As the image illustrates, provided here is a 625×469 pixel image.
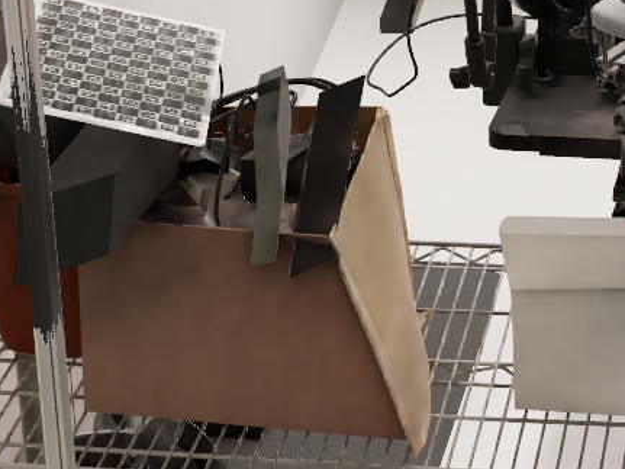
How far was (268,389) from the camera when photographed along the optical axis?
255.1 cm

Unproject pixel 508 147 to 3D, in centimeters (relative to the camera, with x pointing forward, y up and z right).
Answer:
(312.6, 10.0, 22.5)

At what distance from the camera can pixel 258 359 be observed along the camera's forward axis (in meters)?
2.537

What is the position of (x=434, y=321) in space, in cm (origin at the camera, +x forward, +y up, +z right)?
(441.5, -14.1, 19.8)

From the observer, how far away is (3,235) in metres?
2.645

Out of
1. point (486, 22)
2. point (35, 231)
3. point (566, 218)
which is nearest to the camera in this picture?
point (35, 231)

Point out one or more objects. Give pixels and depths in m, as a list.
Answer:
- black flat panel (321, 163): 2.536 m
- grey strip (271, 167): 2.498 m
- calibration board (81, 77): 2.572 m
- brown cardboard box (202, 301): 2.525 m
- white cardboard box (590, 267): 2.465 m

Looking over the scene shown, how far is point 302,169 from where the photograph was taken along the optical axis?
2643 millimetres

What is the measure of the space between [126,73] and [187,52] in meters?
0.100

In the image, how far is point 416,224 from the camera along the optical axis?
4787 millimetres

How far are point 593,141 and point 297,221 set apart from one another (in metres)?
0.708

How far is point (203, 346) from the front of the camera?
8.351ft

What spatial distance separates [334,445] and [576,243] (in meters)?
1.672

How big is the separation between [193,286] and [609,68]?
2.773 ft

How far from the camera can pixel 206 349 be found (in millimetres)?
2546

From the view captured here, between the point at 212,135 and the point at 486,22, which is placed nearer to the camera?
the point at 212,135

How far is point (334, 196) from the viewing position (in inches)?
98.53

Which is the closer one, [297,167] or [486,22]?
[297,167]
